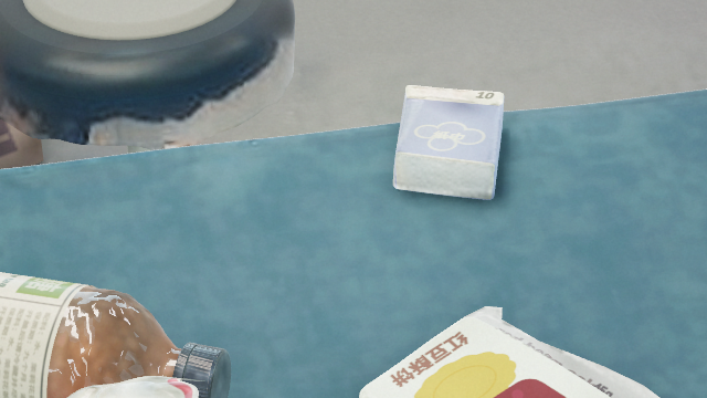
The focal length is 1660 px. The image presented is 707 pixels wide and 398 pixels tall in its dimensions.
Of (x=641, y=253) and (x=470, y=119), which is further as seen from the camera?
(x=470, y=119)

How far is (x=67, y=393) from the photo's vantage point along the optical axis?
0.641 m

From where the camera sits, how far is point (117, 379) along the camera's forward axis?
0.644m

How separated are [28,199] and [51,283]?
170mm

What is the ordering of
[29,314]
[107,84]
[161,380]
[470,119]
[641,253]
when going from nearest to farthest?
[161,380] < [29,314] < [641,253] < [470,119] < [107,84]

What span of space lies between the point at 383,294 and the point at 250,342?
6.9cm

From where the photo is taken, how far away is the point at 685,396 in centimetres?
70.8

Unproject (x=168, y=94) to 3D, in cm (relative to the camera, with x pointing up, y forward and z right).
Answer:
(9.4, 149.7, -16.7)

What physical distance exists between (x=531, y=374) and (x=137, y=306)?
0.530 ft

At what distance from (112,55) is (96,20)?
0.164ft

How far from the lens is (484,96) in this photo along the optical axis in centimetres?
87.2

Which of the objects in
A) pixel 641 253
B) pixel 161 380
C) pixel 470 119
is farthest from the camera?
pixel 470 119

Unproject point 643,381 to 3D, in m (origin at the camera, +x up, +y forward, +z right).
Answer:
(-0.079, 0.716, 0.125)

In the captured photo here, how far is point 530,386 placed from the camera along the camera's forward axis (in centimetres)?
66.6

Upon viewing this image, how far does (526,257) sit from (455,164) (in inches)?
2.48

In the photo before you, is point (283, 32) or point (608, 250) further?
point (283, 32)

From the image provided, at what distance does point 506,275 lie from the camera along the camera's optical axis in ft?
2.555

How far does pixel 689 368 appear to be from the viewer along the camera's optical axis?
723 millimetres

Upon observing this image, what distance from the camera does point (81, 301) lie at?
657mm

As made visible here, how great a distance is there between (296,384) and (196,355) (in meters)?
0.073

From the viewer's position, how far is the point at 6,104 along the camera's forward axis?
5.090ft

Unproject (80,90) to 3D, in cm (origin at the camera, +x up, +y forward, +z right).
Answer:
(9.8, 149.2, -24.6)
